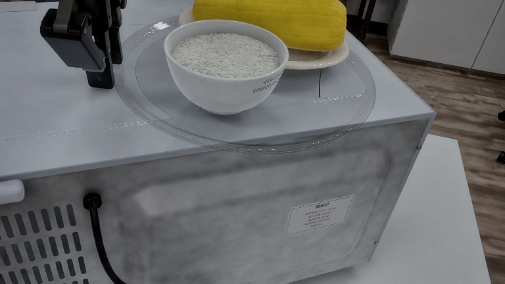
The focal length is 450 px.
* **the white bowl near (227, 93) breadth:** 0.088 m.
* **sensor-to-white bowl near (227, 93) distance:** 0.335 m.
